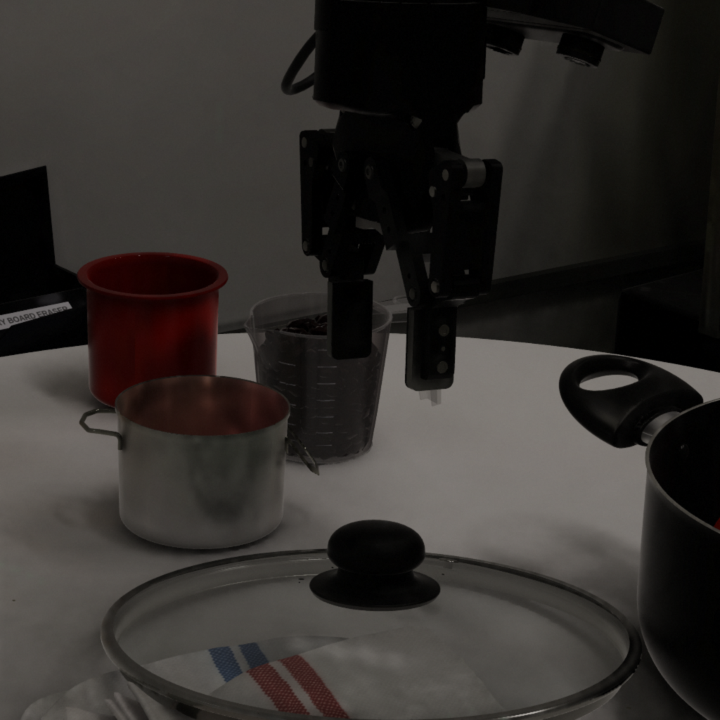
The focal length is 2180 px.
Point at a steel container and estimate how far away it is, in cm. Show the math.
Pixel: (228, 458)
Endpoints: (118, 496), (287, 422)
Size in the image = sqrt((287 - 118)^2 + (496 - 422)^2) = 184 px
True size: about 9.9 cm
Distance from the camera = focal length * true size / size in the image = 2180 * 9.9 / 184 = 117.3 cm
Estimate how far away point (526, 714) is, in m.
0.90
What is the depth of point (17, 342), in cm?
171.4
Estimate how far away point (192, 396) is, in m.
1.21
